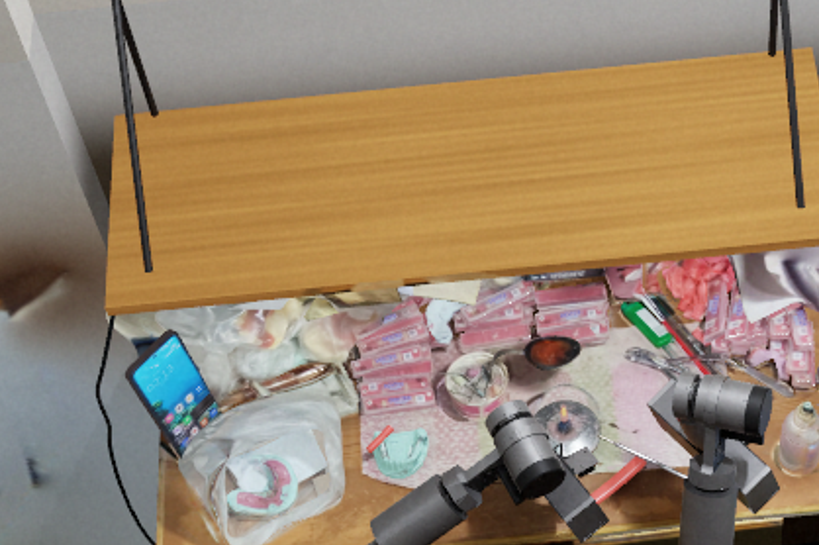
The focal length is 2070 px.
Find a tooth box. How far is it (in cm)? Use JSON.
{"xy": [386, 359], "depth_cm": 266.6}
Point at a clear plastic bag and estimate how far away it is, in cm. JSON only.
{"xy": [330, 489], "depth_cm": 256.7}
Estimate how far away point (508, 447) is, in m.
2.229
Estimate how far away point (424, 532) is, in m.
2.249
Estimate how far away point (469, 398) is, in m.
2.620
